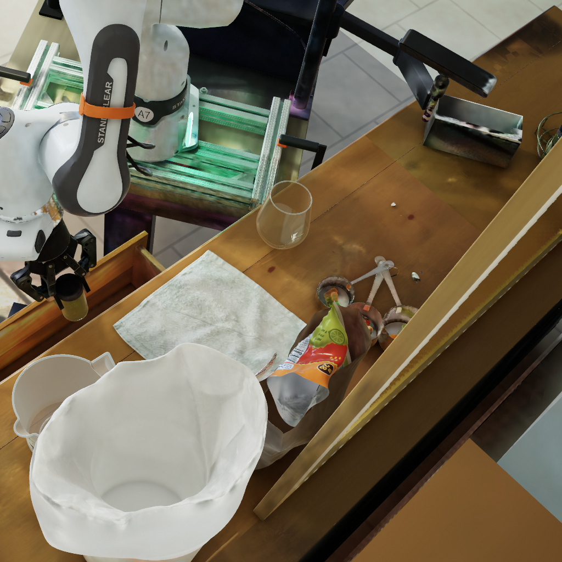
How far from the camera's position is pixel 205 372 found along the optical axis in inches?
40.85

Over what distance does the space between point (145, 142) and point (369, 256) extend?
0.448 metres

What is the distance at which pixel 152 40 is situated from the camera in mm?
1456

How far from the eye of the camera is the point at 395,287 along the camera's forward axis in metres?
1.538

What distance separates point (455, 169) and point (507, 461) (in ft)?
3.138

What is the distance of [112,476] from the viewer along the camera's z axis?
1.194m

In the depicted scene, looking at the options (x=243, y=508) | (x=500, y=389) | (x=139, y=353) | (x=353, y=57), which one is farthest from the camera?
(x=353, y=57)

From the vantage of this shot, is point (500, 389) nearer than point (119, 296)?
No

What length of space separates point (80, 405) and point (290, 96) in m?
1.048

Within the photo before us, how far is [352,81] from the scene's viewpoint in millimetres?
3090

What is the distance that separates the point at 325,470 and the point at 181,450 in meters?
0.281

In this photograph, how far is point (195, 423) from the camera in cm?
106.9

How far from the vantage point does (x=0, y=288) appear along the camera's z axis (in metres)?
2.388

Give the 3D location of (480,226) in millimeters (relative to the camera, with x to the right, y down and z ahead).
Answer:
(364, -99, 1651)

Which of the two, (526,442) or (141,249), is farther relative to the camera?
(526,442)

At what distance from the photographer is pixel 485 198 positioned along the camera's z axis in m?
1.693

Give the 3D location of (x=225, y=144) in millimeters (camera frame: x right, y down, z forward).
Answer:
(-109, -267, 1775)
